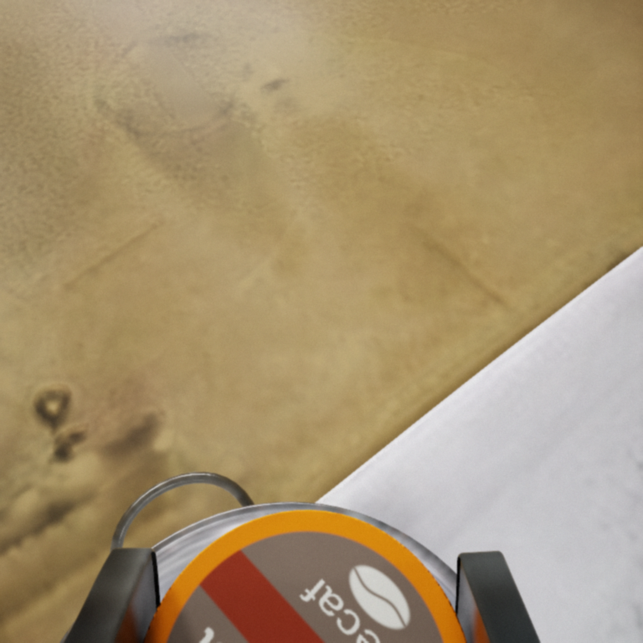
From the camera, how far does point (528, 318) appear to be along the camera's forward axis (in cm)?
24.1

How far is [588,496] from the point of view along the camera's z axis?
20.7cm

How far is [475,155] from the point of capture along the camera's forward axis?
28.0 centimetres

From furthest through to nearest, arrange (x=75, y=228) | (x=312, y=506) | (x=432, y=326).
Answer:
(x=75, y=228) > (x=432, y=326) > (x=312, y=506)

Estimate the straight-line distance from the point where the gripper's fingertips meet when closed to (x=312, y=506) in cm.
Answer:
5.3

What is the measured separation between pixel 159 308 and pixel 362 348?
0.280 feet

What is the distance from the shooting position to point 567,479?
0.209 metres

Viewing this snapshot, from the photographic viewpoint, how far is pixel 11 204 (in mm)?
267

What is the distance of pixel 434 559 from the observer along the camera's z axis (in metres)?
0.149

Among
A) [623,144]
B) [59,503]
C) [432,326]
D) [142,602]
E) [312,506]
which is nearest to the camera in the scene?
[142,602]

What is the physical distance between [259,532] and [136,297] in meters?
0.169

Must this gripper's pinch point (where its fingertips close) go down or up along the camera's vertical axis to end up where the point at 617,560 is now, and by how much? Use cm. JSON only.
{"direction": "down", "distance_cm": 3.3}

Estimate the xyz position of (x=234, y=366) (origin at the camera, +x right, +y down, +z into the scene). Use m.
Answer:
(-0.034, 0.018, 0.231)

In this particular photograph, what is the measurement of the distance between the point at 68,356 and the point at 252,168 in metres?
0.117

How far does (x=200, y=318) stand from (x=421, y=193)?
11.5cm

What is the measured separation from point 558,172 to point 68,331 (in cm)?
22.8

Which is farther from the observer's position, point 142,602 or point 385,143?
point 385,143

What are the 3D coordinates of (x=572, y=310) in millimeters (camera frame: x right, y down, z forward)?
(95, -4, 224)

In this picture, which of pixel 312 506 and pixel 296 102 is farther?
pixel 296 102

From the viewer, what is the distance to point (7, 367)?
0.231 m

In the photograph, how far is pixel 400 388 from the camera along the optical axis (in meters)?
0.227

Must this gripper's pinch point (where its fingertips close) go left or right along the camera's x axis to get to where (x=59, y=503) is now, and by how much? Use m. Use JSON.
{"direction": "left", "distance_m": 0.090}

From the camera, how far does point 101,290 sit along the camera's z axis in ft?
0.810

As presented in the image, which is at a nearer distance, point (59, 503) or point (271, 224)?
point (59, 503)

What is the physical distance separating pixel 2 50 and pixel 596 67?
0.313 m

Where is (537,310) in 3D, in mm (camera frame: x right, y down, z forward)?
(89, -5, 242)

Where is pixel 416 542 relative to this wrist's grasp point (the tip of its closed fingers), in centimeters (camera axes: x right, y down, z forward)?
(2.7, 0.9, 4.9)
